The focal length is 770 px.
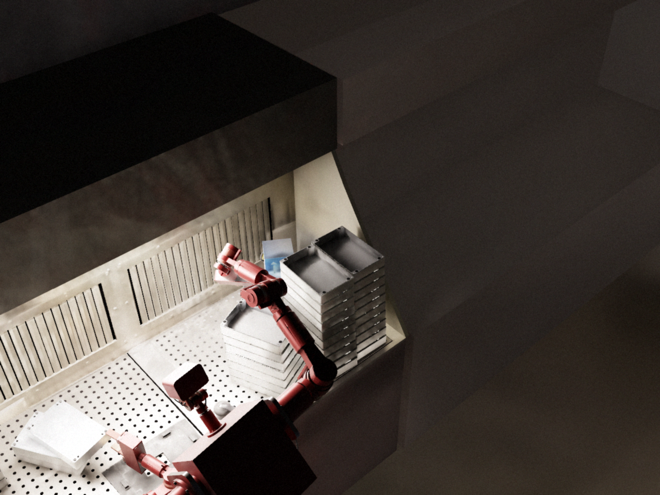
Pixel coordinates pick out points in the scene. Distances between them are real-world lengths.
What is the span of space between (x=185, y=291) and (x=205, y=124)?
2.989ft

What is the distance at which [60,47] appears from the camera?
296.0 centimetres

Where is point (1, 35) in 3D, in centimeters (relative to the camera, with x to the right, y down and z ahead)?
(-118.3, -76.3, 278.9)

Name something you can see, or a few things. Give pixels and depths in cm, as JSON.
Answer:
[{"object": "silver metal box", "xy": [68, 440], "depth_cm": 266.1}]

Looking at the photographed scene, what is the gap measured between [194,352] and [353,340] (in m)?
0.66

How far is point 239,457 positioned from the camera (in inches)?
88.74

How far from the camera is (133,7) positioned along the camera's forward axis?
10.125ft

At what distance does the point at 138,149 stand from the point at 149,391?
1034 mm

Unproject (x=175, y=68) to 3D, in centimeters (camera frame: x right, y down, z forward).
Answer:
(-57.0, -65.9, 284.6)

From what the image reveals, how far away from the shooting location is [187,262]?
10.275 feet

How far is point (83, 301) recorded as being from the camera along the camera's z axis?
286.8 centimetres

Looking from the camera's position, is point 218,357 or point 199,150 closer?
point 199,150

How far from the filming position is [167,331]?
10.608ft

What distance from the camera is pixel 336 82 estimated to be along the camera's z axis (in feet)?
9.16

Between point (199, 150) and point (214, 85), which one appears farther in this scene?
point (214, 85)

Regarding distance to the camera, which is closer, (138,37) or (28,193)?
(28,193)

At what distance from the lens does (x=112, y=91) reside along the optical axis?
2719 millimetres

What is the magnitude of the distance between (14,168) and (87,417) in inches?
36.60
